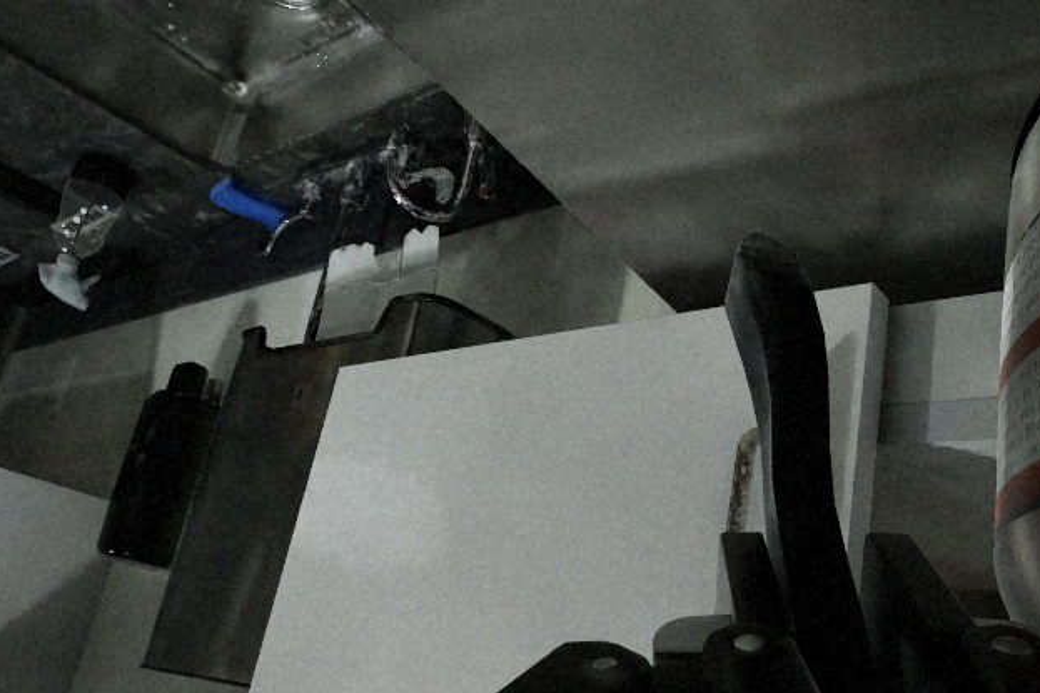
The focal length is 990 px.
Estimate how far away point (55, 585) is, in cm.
144.6
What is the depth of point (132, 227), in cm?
167.6
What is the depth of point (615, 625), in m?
0.462
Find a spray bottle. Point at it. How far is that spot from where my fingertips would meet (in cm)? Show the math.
Where the fingertips would meet: pixel (807, 585), depth ≈ 16.9 cm
Spray bottle: pixel (87, 184), depth ≈ 143.1 cm
Ahead = object depth - fingertip depth = 143.1 - 16.9 = 126.2 cm
Right of the fingertips ≈ -75.4 cm
Down from the fingertips ≈ -34.4 cm
Distance = sqrt(ahead^2 + right^2 + down^2) = sqrt(126.2^2 + (-75.4)^2 + (-34.4)^2) = 151.0 cm
